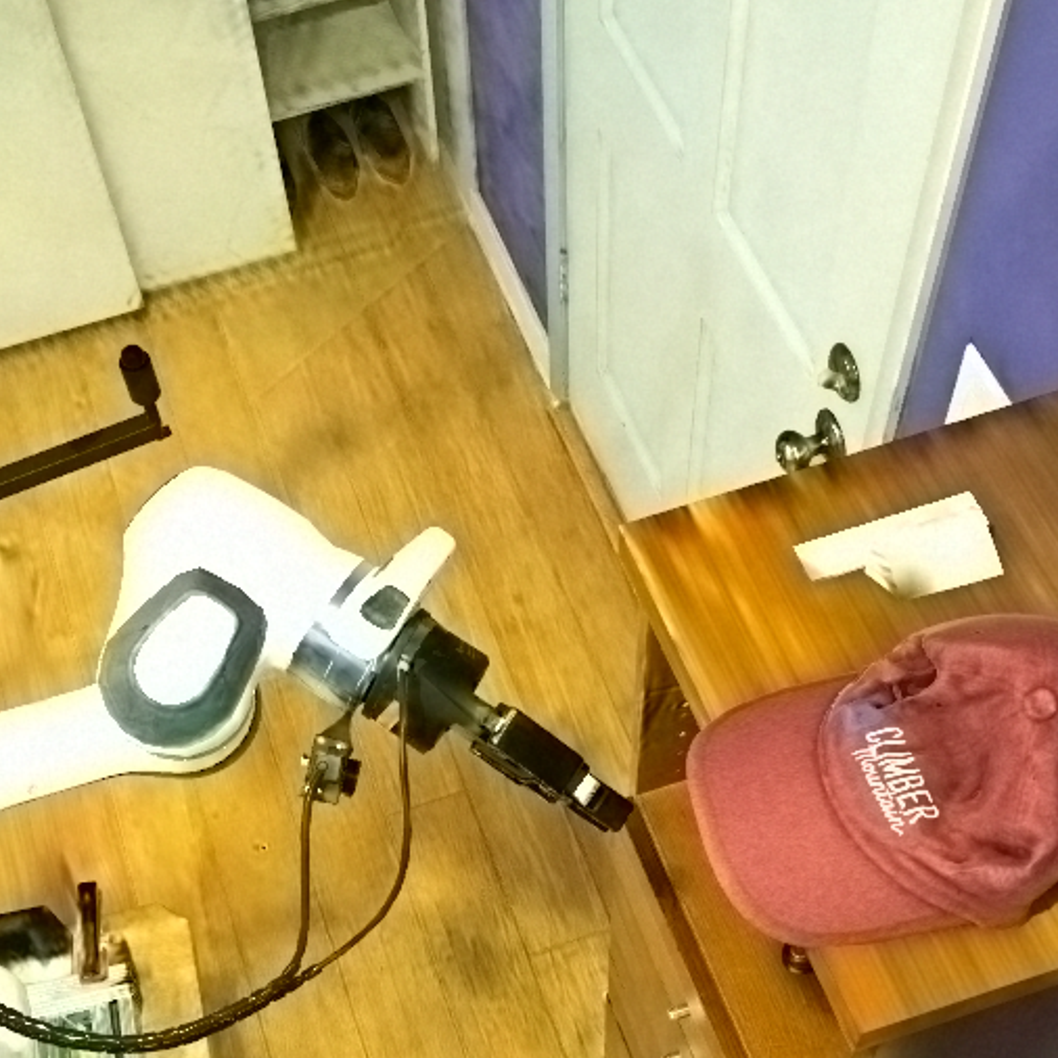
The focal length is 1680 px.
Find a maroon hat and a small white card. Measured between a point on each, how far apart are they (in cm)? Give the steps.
Maroon hat: at (822, 849), depth ≈ 94.2 cm
Small white card: at (958, 548), depth ≈ 104.3 cm
Gap in the image plane ≈ 20.8 cm
Depth gap = 104.3 − 94.2 = 10.1 cm
Straight-line distance = √(gap in the image plane² + depth gap²) = √(20.8² + 10.1²) = 23.1 cm
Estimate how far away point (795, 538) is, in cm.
108.4
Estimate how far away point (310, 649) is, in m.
1.03
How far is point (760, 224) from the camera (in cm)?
189.8
